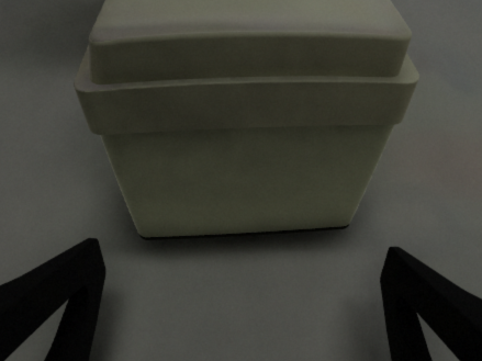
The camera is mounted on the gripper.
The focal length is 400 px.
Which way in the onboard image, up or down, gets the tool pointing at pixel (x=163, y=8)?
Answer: Go up to aim at pixel (x=163, y=8).
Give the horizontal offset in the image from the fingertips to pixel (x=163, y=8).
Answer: Estimate: 0.02 meters left.
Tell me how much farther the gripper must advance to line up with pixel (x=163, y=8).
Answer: 0.01 meters in the pointing direction.
